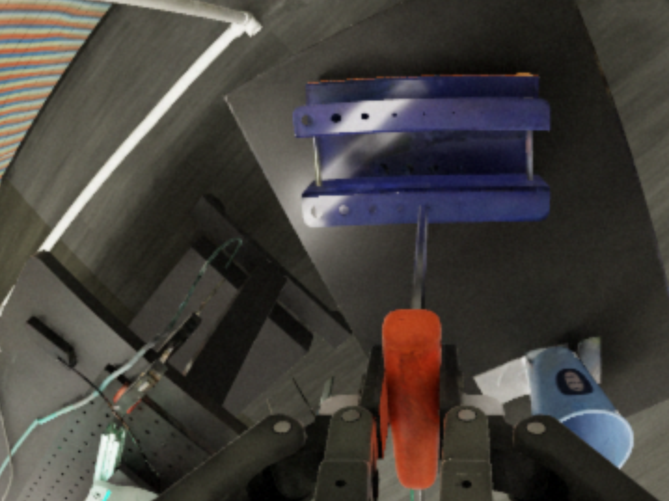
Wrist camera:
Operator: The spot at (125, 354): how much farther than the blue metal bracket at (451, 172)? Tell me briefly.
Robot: Roughly 11.9 cm farther from the camera.
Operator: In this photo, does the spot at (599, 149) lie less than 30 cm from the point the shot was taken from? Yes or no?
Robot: no
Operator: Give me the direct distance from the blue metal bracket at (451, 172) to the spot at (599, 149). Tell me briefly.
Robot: Close to 13.7 cm.
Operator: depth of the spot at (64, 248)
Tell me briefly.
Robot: Close to 172.2 cm.
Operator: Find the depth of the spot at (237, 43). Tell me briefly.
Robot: Close to 140.1 cm.
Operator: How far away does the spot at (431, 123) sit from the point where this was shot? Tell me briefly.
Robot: Roughly 38.2 cm.
